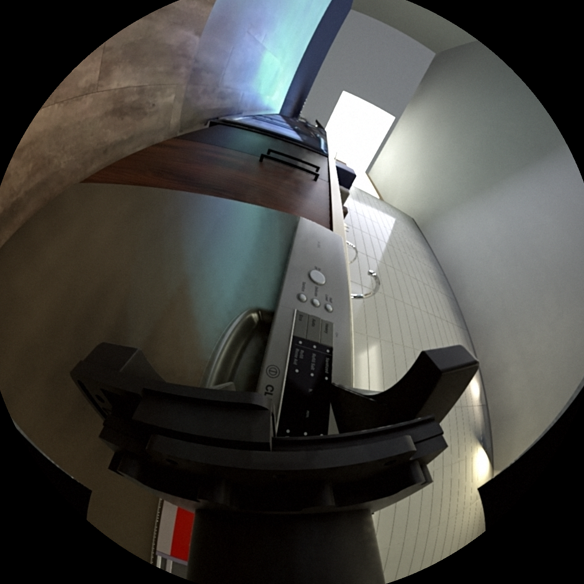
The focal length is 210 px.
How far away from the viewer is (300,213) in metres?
0.515

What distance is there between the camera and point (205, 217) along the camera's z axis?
0.965 ft

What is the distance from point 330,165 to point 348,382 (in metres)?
1.094

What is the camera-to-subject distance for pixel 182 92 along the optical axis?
59.5 cm

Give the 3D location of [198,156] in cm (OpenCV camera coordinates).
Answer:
(-31.7, -46.0, 57.5)

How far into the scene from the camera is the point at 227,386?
129mm

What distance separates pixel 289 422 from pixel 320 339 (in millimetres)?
85

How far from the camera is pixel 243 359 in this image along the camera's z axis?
0.634 ft

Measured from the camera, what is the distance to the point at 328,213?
570 millimetres

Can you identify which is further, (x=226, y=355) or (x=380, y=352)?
(x=380, y=352)

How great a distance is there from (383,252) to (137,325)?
6.606 ft

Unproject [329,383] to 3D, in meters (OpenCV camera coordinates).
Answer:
(0.033, 0.082, 0.176)

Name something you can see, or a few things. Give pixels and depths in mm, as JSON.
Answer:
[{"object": "cabinet door", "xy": [266, 146], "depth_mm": 865}]

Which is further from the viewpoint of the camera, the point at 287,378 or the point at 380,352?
the point at 380,352

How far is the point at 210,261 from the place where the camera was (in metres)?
0.241

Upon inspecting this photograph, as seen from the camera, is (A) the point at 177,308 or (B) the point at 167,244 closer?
(A) the point at 177,308

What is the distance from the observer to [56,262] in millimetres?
169

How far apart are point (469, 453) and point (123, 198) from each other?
207.1 centimetres
